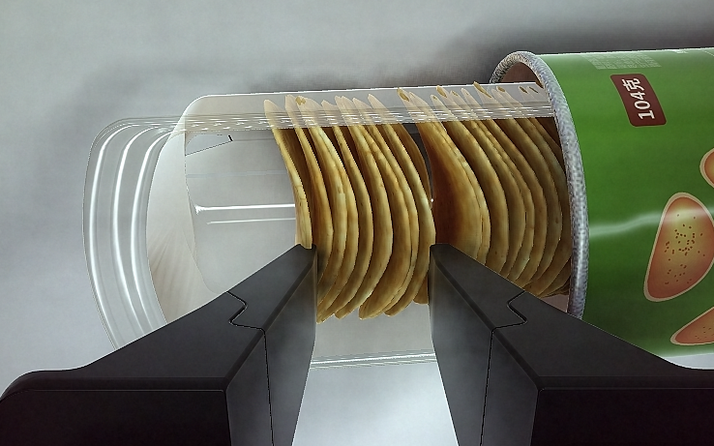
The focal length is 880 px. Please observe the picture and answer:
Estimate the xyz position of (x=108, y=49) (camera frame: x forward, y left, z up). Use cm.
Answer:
(19.6, 5.5, 3.8)

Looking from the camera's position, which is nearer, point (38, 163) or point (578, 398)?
point (578, 398)

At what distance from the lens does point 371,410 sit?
0.865ft

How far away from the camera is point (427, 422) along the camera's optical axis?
269 millimetres

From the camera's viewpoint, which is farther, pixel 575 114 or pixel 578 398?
pixel 575 114

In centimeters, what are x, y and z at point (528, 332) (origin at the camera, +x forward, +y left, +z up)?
(12.3, -2.4, -1.5)

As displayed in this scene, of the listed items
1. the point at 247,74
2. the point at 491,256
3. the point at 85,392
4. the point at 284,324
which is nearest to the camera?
the point at 85,392

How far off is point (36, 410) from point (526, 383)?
0.196 feet

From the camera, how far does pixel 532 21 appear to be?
0.206 m

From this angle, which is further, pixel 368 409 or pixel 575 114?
pixel 368 409

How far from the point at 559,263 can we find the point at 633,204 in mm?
28

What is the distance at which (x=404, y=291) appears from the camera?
18.1 centimetres

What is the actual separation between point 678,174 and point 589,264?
0.023 meters

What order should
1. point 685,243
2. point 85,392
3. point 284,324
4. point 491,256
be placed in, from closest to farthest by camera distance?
point 85,392 < point 284,324 < point 685,243 < point 491,256

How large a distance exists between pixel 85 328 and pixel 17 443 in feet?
0.420

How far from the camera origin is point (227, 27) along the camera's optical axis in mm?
197

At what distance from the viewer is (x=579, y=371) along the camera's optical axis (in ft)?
0.355

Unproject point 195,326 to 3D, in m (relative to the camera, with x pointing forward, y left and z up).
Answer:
(0.125, 0.023, -0.015)

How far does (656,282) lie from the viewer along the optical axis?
0.163 m

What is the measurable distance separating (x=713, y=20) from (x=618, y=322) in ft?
0.291

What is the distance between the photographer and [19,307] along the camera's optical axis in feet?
0.747

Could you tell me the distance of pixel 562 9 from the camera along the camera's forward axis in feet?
0.674

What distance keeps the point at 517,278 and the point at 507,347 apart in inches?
2.74
